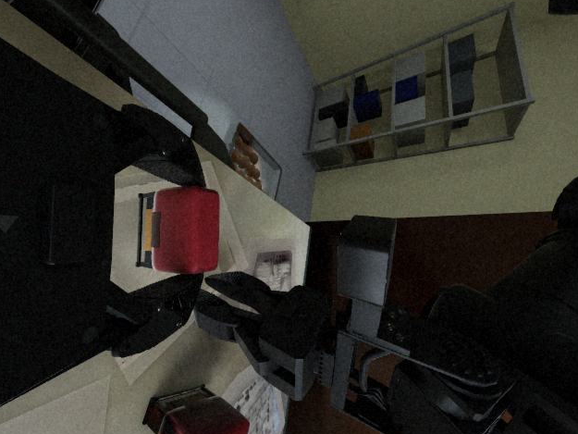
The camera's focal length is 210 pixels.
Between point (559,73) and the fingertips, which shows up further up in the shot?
point (559,73)
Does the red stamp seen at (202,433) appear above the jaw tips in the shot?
no
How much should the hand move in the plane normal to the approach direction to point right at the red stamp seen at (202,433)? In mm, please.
left 3 millimeters / down 196 millimeters
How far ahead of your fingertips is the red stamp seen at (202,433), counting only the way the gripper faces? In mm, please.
8 millimeters
